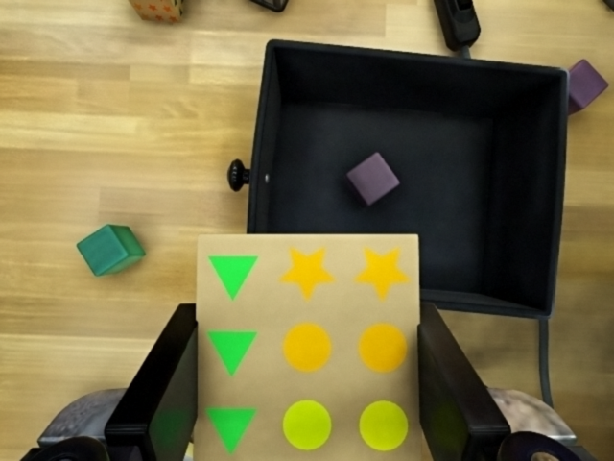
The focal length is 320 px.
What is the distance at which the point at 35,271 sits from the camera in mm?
233

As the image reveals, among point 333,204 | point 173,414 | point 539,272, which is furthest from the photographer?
point 333,204

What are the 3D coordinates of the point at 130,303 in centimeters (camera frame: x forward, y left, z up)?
(23.3, 12.7, -5.3)

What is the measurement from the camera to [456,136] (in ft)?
0.752

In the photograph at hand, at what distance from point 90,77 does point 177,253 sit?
0.147 metres

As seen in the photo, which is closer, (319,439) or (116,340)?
(319,439)

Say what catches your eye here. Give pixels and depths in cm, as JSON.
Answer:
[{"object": "green cube", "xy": [102, 251], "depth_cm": 20.8}, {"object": "lamp cord switch", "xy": [462, 29], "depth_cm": 22.8}, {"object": "purple cube", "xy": [370, 189], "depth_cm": 20.3}]

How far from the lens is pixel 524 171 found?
19.4 cm

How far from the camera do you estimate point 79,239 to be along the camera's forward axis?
0.235 metres

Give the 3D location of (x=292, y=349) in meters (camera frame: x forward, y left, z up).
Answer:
(0.079, 0.004, -0.029)

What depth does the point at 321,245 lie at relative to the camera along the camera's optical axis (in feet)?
0.263

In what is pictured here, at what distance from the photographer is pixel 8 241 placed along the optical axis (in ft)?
0.768

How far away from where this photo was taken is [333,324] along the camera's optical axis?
7.9cm

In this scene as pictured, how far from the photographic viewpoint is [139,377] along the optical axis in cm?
6.3

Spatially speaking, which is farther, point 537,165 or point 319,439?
point 537,165

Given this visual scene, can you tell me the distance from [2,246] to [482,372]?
35.9cm

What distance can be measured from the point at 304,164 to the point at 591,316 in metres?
0.237

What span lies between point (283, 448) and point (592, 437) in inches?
10.98
